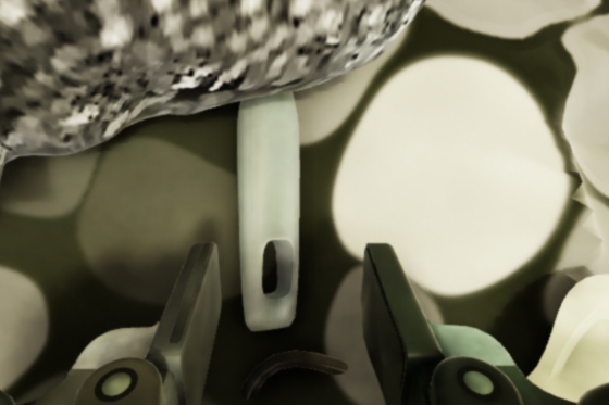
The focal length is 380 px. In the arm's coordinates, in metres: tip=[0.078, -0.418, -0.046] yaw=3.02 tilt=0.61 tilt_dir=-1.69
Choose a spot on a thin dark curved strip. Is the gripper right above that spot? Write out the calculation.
Thin dark curved strip: at (307, 361)
Spot straight below the gripper: (289, 269)
Gap right in the picture ≈ 0.006 m
Gap up in the picture ≈ -0.031 m
Picture right, in the arm's axes = (cos(yaw), sin(yaw)) = (cos(3.02), sin(3.02)) = (-0.993, 0.121)
Picture up, in the arm's axes = (-sin(yaw), cos(yaw)) = (-0.121, -0.993)
Move = gap right × picture right + gap up × picture up = 0.006 × (-0.993, 0.121) + (-0.031) × (-0.121, -0.993) = (-0.002, 0.032) m
Target = tip + move = (0.078, -0.418) + (-0.002, 0.032) = (0.076, -0.386) m
Length of the move = √((-0.002)² + 0.032²) = 0.032 m
Lined up (within 0.02 m)? 0.032 ≥ 0.02, so no
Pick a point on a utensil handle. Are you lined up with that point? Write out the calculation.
Utensil handle: at (266, 214)
Spot straight below the gripper: (289, 269)
Gap right in the picture ≈ -0.008 m
Gap up in the picture ≈ 0.019 m
Picture right, in the arm's axes = (cos(yaw), sin(yaw)) = (cos(3.02), sin(3.02)) = (-0.993, 0.121)
Picture up, in the arm's axes = (-sin(yaw), cos(yaw)) = (-0.121, -0.993)
Move = gap right × picture right + gap up × picture up = -0.008 × (-0.993, 0.121) + 0.019 × (-0.121, -0.993) = (0.006, -0.020) m
Target = tip + move = (0.078, -0.418) + (0.006, -0.020) = (0.084, -0.438) m
Length of the move = √(0.006² + (-0.020)²) = 0.021 m
Lined up (within 0.02 m)? 0.021 ≥ 0.02, so no
